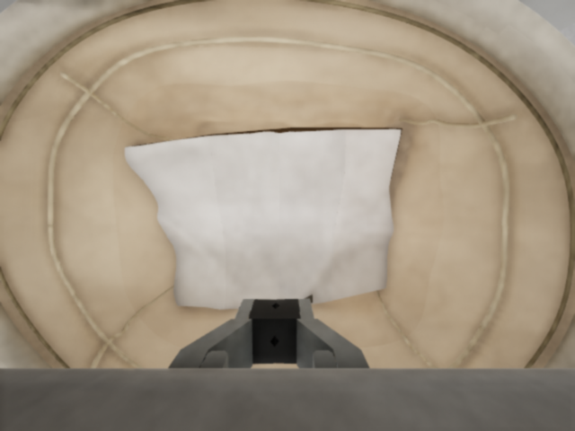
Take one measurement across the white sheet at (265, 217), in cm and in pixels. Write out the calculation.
Physical size ≈ 23.3 cm
Edges: (160, 224), (390, 210)
Size in the image = sqrt((390 - 160)^2 + (224 - 210)^2) = 230 px
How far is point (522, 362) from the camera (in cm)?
11.0
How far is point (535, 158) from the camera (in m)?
0.104
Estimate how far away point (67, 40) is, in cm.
10.3
